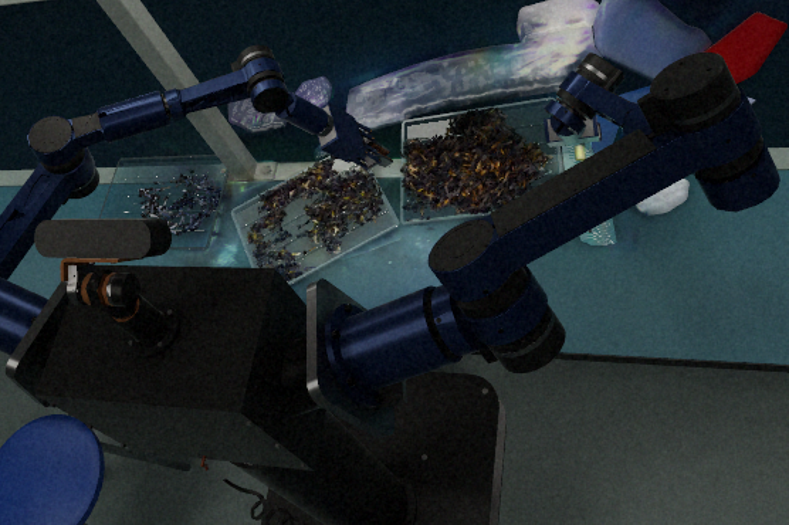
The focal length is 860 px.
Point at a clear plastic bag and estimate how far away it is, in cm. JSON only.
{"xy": [562, 26], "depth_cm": 181.0}
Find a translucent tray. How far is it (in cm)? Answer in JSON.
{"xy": [294, 210], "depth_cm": 179.1}
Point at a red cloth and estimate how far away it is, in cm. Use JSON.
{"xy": [749, 44], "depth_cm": 163.5}
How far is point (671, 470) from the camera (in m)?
1.986
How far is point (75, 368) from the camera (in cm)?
106.7
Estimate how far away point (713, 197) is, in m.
0.899
